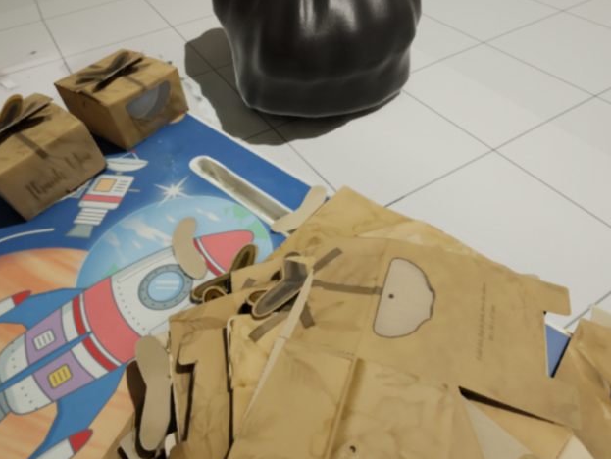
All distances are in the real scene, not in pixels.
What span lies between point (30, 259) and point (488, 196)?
0.650 meters

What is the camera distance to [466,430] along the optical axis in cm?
17.4

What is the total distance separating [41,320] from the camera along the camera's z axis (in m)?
0.283

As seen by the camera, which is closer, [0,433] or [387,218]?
[0,433]

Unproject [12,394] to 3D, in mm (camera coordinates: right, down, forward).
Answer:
(-177, 100, 250)

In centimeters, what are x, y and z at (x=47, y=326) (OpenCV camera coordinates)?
(-17.4, 6.5, 28.0)

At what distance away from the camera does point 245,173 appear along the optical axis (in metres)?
0.371

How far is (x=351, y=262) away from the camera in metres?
0.245

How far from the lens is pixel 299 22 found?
2.210ft

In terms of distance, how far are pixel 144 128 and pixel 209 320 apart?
9.47 inches

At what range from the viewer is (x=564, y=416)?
183 mm

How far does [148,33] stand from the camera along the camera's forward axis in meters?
1.182

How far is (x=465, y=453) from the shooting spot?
0.552 feet

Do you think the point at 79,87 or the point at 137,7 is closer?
the point at 79,87

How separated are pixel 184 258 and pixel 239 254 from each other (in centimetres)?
4.1

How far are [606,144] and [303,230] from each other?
73.6 cm

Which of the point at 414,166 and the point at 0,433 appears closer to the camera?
the point at 0,433
